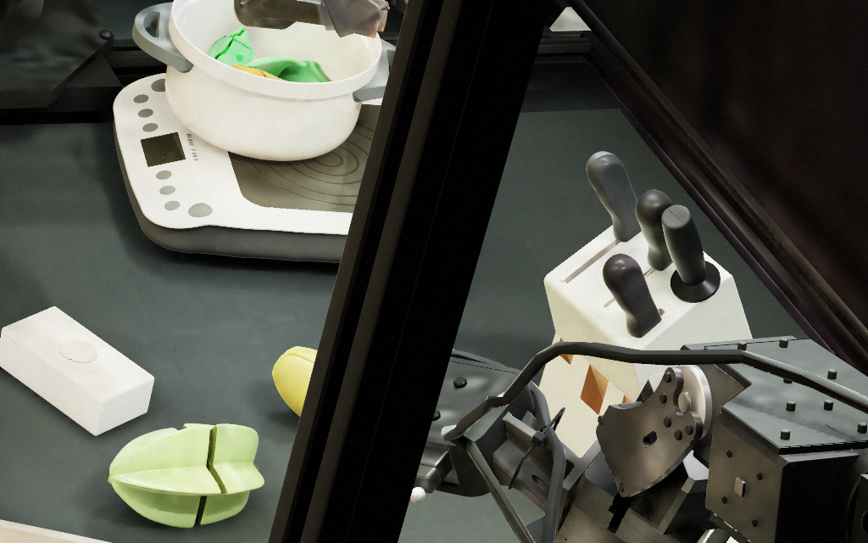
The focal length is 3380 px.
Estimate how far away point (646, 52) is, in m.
2.055
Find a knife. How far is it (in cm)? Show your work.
Pixel: (623, 275)
Edge pixels: (616, 301), (648, 286)
Apparent size = √((648 - 616)² + (301 - 286)²) = 35 px
Real size ≈ 1.7 cm
Distance from the camera = focal length · real size / apparent size = 3380 · 1.7 / 35 = 164.2 cm
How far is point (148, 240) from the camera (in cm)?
179.4
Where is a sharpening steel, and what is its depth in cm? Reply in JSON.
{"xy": [700, 287], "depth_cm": 162.0}
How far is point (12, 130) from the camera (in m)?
1.854
